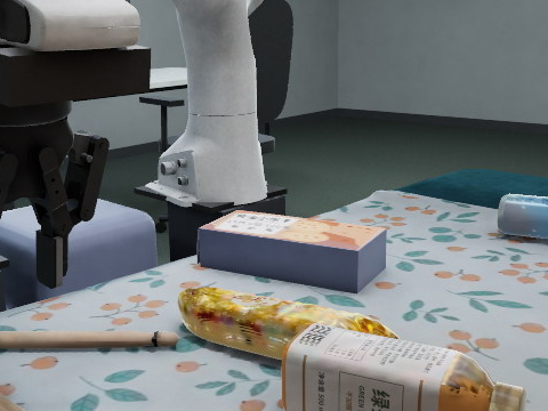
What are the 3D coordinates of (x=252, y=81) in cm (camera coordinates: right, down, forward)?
(-3.3, -19.5, 114.6)

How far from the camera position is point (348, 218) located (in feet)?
3.52

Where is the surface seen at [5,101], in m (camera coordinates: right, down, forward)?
(-0.134, -0.052, 0.359)

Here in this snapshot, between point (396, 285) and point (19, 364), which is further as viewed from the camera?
point (396, 285)

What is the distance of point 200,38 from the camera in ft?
3.54

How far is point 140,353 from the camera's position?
25.60 inches

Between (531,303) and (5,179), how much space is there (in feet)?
1.79

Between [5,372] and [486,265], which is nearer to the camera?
[5,372]

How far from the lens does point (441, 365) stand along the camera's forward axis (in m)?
0.50

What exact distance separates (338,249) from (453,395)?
31.7 centimetres

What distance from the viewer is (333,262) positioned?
786 mm

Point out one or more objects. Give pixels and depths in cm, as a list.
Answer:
- wooden stick [10, 343]: 65.4 cm

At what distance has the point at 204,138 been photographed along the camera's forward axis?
114.2 centimetres

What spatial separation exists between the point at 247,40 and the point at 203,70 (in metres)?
0.08

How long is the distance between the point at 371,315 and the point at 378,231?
138 mm

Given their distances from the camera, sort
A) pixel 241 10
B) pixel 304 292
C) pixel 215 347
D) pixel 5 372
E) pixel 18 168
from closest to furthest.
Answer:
pixel 18 168 < pixel 5 372 < pixel 215 347 < pixel 304 292 < pixel 241 10

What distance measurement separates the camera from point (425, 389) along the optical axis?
483mm

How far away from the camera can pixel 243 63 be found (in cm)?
111.8
